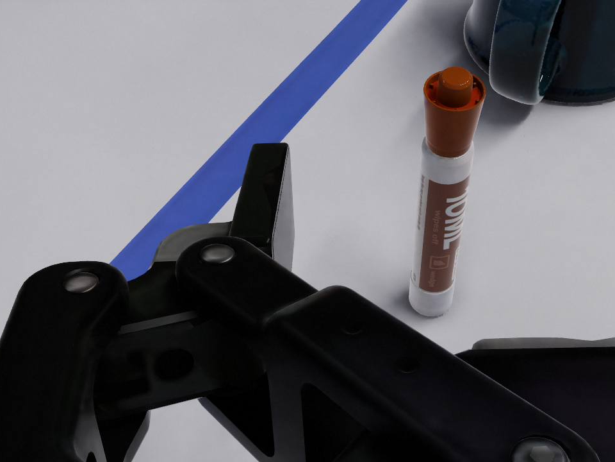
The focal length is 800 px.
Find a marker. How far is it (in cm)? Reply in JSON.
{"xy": [439, 266], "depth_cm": 30.0}
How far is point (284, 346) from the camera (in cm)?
9.5
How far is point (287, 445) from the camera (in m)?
0.104
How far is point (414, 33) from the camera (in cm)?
44.3
